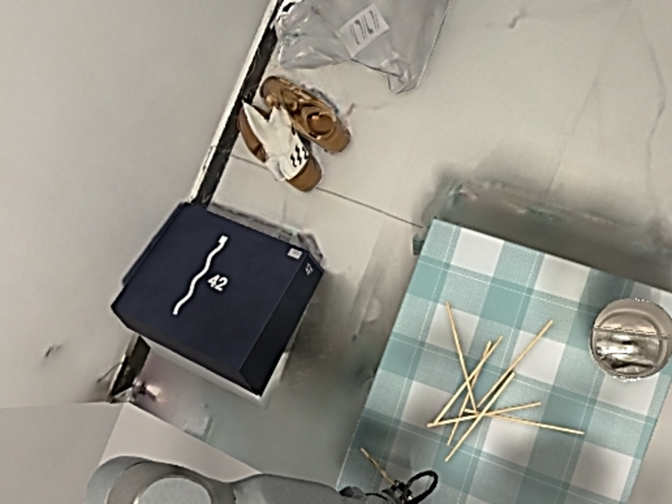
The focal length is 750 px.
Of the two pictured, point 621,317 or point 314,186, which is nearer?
point 621,317

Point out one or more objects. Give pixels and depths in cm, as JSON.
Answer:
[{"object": "dark navy shoe box", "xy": [228, 300], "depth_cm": 174.4}, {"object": "brown shoe", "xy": [323, 120], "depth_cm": 195.2}, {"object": "white utensil holder", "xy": [646, 348], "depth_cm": 127.1}]

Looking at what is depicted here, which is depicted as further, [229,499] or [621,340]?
[621,340]

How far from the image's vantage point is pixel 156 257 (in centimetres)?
184.9

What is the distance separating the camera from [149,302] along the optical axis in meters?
1.775

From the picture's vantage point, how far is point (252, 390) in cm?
167.1

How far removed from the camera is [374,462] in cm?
136.4

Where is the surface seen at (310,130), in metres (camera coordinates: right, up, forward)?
(-0.066, 0.302, 1.885)

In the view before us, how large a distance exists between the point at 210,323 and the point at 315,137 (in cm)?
53.0

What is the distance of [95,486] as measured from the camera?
2.625ft

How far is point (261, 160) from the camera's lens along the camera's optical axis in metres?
1.950

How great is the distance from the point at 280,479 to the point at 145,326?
2.998ft

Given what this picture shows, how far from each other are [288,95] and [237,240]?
398mm

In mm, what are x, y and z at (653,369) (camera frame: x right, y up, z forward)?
(505, -188, 1230)

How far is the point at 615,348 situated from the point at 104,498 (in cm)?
87.2

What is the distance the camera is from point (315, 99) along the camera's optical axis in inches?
74.23

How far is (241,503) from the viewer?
2.861ft

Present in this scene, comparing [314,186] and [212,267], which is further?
[314,186]
